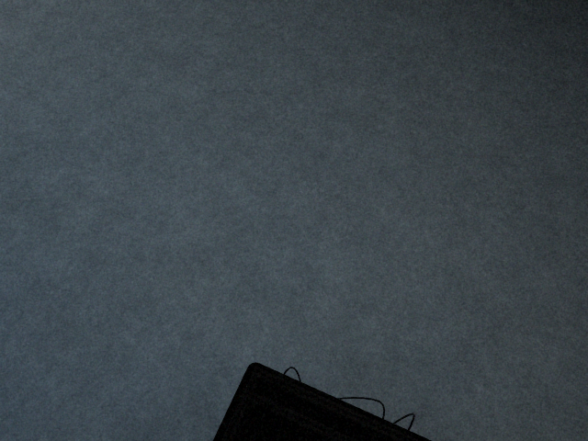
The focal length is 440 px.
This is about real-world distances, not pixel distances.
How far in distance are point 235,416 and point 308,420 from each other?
0.162 meters

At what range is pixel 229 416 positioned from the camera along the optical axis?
100.6 cm

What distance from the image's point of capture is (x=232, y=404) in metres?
1.020

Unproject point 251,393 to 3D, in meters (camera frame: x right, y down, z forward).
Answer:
(-0.096, 0.389, 0.998)

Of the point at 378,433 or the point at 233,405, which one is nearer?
the point at 378,433

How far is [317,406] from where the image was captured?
1029 millimetres

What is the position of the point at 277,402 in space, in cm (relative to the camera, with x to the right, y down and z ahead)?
(-3.7, 42.2, 102.9)

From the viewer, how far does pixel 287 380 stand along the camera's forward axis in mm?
1018

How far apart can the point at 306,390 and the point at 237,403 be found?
163 mm

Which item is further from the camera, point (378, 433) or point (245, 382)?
point (245, 382)

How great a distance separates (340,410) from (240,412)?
225 millimetres

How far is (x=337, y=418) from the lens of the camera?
1.018m

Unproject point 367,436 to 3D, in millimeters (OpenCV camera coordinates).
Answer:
(167, 488, 1001)

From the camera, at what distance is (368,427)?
975 millimetres

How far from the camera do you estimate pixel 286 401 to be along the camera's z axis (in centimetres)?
103.1

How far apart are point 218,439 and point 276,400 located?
15.1 cm

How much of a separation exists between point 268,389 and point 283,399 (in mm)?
41

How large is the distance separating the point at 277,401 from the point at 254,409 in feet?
0.175

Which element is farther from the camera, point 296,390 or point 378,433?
point 296,390

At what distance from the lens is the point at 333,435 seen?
96.1cm

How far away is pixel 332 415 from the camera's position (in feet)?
3.348
